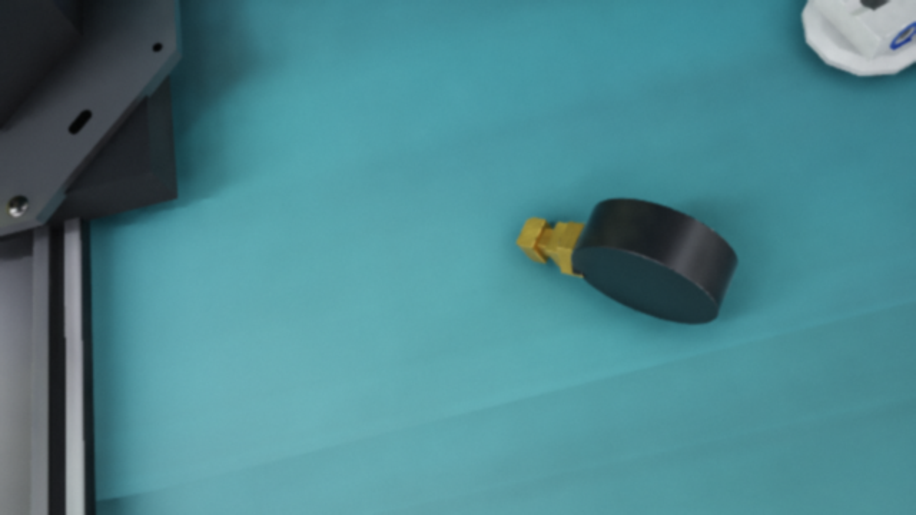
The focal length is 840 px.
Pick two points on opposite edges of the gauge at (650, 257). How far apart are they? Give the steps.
Actual size ≈ 6.3 cm
Opposite edges: (559, 221), (728, 289)
Size in the image = √((728 - 559)² + (289 - 221)²) = 182 px
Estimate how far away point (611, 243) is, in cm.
25.5
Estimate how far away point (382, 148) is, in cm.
33.6
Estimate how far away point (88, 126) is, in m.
0.315
